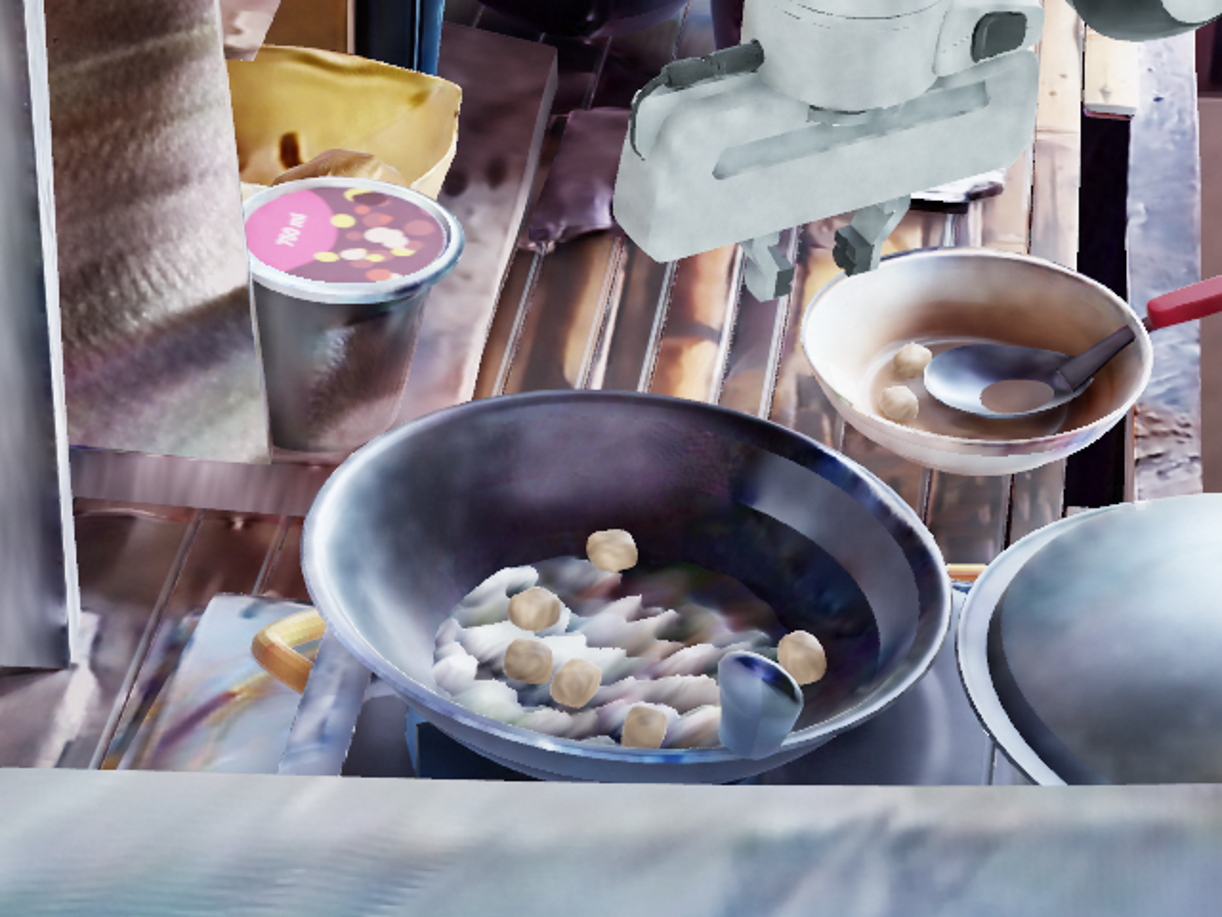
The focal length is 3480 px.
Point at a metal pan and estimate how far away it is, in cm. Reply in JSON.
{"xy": [879, 604], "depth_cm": 150.3}
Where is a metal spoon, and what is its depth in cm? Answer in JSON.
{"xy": [942, 373], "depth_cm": 192.5}
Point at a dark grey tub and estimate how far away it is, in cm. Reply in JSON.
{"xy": [337, 362], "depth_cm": 178.0}
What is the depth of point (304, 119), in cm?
199.4
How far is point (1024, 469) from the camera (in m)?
1.874
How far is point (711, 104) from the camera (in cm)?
147.1
